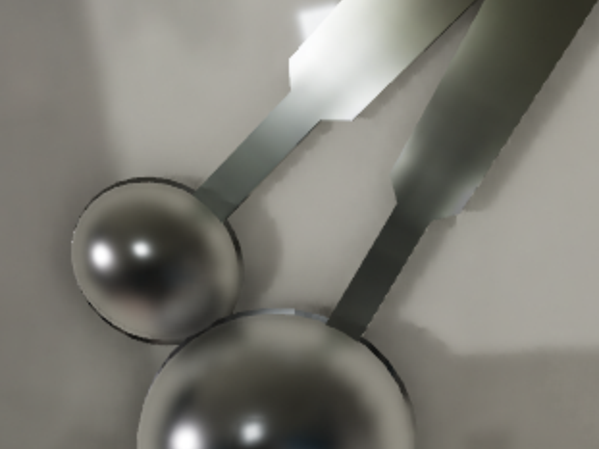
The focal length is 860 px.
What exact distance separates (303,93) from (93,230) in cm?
3.5

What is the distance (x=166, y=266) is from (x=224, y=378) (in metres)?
0.017

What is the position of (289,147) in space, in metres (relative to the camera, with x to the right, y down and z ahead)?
(-0.001, -0.011, 0.122)

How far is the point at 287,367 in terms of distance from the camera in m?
0.115

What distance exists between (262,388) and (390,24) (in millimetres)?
53

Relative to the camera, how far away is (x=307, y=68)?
121 millimetres

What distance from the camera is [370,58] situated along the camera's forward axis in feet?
0.396

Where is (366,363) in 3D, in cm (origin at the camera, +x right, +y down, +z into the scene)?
(0.9, 2.0, 12.2)

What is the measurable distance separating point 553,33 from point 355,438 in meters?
0.061

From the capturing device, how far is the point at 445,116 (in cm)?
12.0

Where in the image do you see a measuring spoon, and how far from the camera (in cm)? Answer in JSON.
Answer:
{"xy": [228, 421], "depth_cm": 11.2}

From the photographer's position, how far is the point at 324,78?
121mm

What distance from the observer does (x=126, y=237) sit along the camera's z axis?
0.115 m

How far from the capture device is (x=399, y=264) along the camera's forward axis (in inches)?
4.86

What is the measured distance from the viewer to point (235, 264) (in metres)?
0.124
